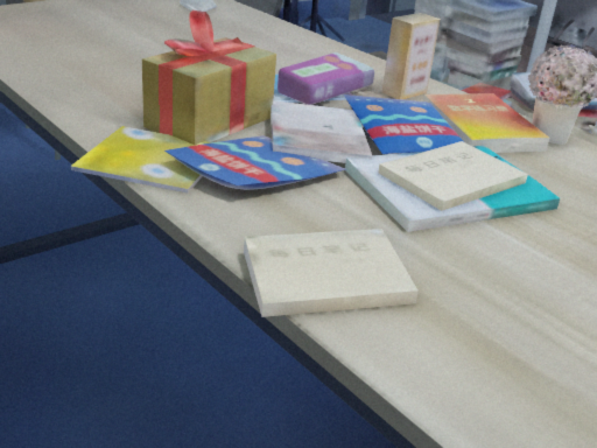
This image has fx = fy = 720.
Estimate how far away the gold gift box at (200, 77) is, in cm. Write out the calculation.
Actual size: about 23.7 cm
Edges: (142, 77), (274, 77)
Apparent size = 274 - 142 = 132 px
Distance from the camera = focal length * actual size / apparent size = 720 * 23.7 / 132 = 129.3 cm
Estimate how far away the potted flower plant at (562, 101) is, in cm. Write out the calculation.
Actual size: about 17.8 cm
Edges: (562, 45), (562, 144)
Apparent size = 144 - 45 = 99 px
Distance from the camera = focal length * actual size / apparent size = 720 * 17.8 / 99 = 129.5 cm
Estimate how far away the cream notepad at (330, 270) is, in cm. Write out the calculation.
Actual size: about 19.2 cm
Edges: (250, 277), (402, 264)
Apparent size = sqrt((402 - 250)^2 + (277 - 264)^2) = 153 px
Distance from the camera = focal length * actual size / apparent size = 720 * 19.2 / 153 = 90.4 cm
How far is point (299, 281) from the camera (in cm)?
85.1
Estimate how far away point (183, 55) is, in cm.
122.5
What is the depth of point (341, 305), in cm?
83.9
